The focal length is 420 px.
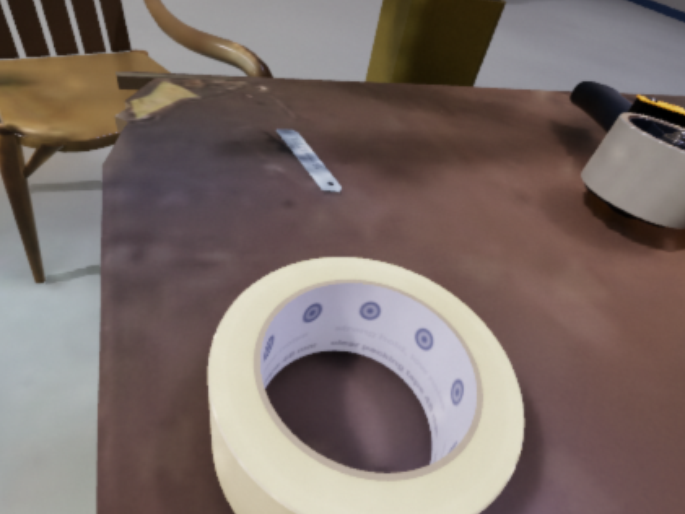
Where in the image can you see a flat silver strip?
(290, 139)

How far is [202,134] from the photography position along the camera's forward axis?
33.9 centimetres

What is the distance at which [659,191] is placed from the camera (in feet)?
0.978

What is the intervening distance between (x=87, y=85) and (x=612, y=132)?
1.164m

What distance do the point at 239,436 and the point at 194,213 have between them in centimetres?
17.7

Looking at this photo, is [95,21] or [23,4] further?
[95,21]

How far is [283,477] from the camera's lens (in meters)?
0.112

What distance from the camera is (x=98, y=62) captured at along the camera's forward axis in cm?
117.6

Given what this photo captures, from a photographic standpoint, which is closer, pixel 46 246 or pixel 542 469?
pixel 542 469

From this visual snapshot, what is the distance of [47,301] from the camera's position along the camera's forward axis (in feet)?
3.447

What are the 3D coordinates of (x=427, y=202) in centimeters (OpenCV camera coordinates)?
(6.3, -4.1, 32.4)

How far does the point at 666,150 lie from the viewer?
28.8 centimetres

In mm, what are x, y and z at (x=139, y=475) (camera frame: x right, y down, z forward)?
(-74, 79, 148)

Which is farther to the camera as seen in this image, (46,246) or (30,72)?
(46,246)

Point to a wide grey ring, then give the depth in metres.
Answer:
(669, 202), 0.299 metres

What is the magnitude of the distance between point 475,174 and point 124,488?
1.096ft

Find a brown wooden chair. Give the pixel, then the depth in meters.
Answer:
[39, 117], 0.918 meters

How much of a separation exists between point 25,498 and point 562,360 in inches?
36.88

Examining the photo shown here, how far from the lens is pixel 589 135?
0.493m

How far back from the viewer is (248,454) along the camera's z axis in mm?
115
